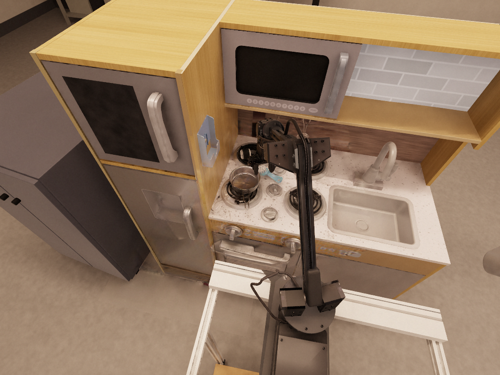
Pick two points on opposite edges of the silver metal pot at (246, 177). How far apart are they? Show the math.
True size: about 8.1 cm
Endpoints: (229, 181), (254, 190)
Apparent size = sqrt((254 - 229)^2 + (190 - 181)^2) = 27 px
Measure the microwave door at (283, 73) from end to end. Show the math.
True size: about 30.9 cm
Endpoints: (223, 67), (349, 81)
Apparent size = sqrt((349 - 223)^2 + (81 - 67)^2) = 127 px
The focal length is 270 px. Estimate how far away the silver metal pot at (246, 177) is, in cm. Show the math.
Depth = focal length * true size / apparent size = 270 * 8.1 / 27 = 81.0 cm
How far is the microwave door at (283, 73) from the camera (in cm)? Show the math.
Depth = focal length * true size / apparent size = 270 * 30.9 / 127 = 65.7 cm
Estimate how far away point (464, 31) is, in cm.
58.4
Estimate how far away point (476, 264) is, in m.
1.376
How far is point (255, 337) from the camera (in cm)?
114.8
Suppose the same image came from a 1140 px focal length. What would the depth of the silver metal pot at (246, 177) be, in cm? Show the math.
Depth = focal length * true size / apparent size = 1140 * 8.1 / 27 = 342.0 cm
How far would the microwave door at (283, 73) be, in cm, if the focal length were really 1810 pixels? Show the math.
Depth = focal length * true size / apparent size = 1810 * 30.9 / 127 = 440.4 cm
